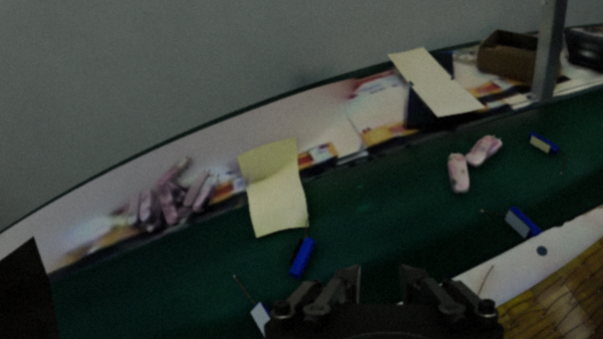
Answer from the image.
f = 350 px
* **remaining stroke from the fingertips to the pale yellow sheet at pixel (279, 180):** 0.394m
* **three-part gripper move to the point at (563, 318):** right by 0.244m, down by 0.117m, forward by 0.137m
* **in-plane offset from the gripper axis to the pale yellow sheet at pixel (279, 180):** left by 0.176m, up by 0.039m
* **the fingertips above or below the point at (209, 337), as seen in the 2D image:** above
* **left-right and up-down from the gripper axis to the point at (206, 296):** left by 0.270m, down by 0.137m
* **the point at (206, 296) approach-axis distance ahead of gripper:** 0.251m
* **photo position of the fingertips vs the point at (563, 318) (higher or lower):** higher
